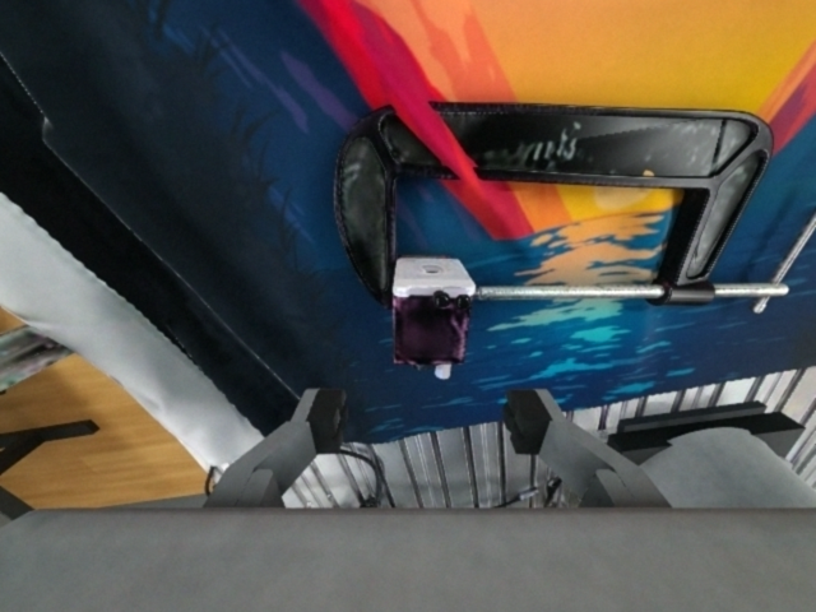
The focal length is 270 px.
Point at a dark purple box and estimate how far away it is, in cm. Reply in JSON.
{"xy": [444, 290], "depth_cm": 13.9}
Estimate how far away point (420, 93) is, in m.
0.16
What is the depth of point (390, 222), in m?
0.18
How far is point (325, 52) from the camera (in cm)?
16.1
